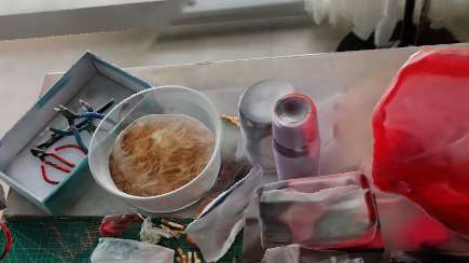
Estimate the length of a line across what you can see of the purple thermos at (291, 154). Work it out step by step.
Real span ≈ 6.5 cm
Edge pixels: (275, 157), (320, 151)
Apparent span = √((320 - 275)² + (157 - 151)²) = 45 px
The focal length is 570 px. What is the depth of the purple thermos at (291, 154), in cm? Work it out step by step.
Distance from the camera = focal length × real span / apparent span = 570 × 6.5 / 45 = 82.3 cm
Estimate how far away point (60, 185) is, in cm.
100.5
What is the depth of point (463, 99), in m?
0.849
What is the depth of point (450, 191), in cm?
83.0
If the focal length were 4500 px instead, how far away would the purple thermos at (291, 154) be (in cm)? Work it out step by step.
Distance from the camera = focal length × real span / apparent span = 4500 × 6.5 / 45 = 650.0 cm
